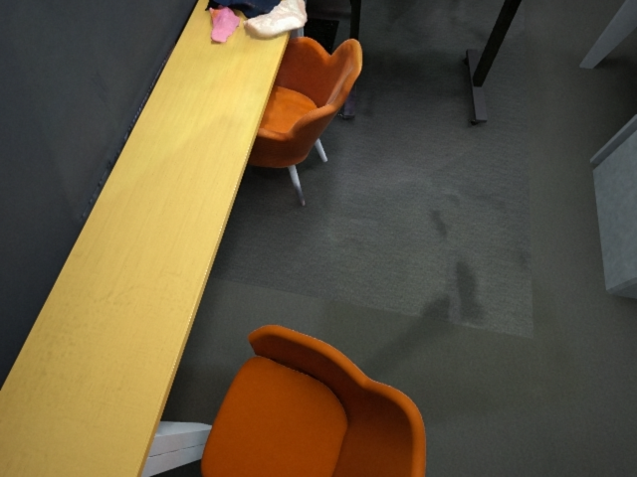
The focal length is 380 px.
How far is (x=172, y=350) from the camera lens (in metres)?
1.10

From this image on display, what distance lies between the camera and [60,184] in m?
1.21

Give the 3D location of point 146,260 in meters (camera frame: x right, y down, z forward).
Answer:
(-0.547, 0.071, 1.217)

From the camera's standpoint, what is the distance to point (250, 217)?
2.12 m

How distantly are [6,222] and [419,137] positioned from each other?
202.7 cm

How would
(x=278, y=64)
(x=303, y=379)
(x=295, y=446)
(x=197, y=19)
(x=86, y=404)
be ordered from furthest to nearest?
(x=197, y=19) → (x=278, y=64) → (x=303, y=379) → (x=295, y=446) → (x=86, y=404)

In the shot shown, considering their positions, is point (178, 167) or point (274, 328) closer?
point (274, 328)

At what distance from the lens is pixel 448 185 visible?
2.18 m

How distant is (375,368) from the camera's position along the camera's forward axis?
1.77 m

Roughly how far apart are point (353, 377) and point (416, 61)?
2.25 meters

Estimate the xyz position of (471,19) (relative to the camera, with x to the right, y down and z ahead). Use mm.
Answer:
(1102, -1583, 2756)

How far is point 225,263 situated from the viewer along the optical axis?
200.9cm

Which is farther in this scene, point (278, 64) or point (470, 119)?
point (470, 119)

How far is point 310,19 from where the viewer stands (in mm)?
2797

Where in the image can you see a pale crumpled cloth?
(261, 24)

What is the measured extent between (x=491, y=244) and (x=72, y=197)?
1.89 m

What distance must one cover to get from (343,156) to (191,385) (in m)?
1.47

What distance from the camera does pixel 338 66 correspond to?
1649mm
